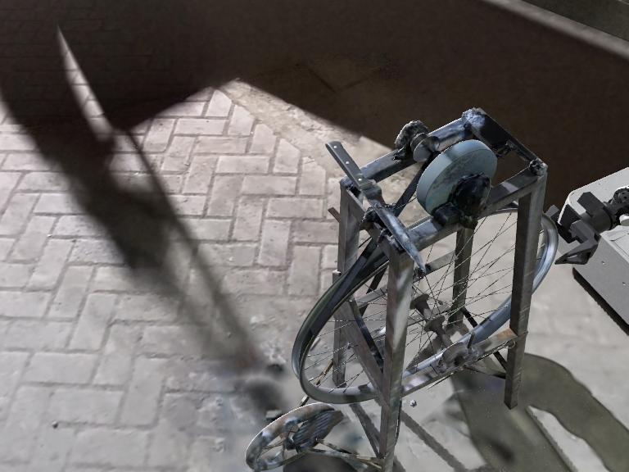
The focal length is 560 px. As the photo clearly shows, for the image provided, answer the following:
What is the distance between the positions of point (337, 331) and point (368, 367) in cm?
17.4

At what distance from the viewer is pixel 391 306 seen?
2.798 feet

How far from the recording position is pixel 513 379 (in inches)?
53.07

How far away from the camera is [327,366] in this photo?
1.457m

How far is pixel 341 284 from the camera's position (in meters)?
0.932

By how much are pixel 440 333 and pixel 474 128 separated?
48.7 cm

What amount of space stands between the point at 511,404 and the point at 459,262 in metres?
0.471

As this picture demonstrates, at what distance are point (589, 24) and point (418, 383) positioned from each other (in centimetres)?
224.0

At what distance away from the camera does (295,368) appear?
1137 millimetres

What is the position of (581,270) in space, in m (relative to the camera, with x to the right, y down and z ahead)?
(0.807, 0.105, 1.682)

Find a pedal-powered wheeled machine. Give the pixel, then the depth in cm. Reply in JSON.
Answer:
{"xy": [467, 194], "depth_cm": 72.2}

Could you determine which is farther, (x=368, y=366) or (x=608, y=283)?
(x=608, y=283)

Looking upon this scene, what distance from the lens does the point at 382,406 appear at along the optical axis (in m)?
1.127

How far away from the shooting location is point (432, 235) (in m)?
0.745

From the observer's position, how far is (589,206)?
1140 mm

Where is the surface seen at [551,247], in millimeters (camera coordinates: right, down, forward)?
(509, 25, 1195)

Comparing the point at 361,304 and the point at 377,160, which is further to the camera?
the point at 361,304

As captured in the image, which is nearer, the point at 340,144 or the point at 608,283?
the point at 340,144
